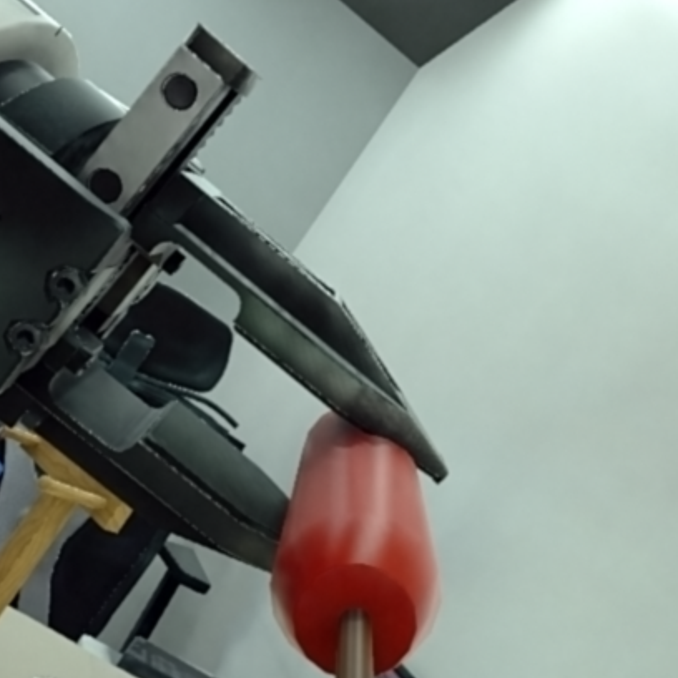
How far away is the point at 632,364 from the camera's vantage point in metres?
1.11

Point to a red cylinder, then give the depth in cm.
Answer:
[351,579], 10.2 cm

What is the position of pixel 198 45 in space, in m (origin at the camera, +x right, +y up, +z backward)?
(-0.023, 0.048, -0.124)

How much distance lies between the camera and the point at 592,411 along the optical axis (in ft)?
3.70

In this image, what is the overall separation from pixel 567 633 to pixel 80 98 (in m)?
0.93

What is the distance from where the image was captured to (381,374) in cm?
14.7

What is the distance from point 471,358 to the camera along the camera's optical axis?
1.55 m

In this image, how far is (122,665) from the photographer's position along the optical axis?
1152 millimetres

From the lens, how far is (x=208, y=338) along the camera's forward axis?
1.53 meters

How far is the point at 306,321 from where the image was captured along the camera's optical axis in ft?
0.47

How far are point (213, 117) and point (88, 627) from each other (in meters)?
1.53

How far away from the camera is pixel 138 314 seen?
149.3 centimetres

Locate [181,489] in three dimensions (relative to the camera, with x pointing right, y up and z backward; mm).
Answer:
(-29, -27, -144)
